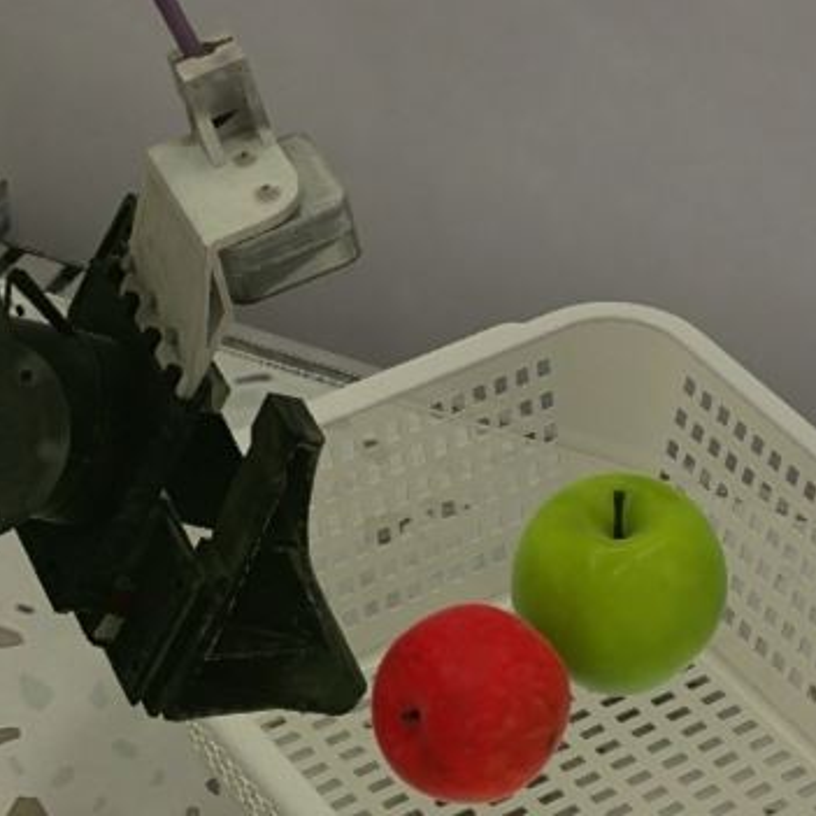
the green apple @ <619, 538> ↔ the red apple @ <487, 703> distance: 0.3 feet.
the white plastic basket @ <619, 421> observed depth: 4.4 feet.
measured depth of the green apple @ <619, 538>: 4.2 feet.
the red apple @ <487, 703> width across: 0.2 feet.
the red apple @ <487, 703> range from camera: 4.0 feet.
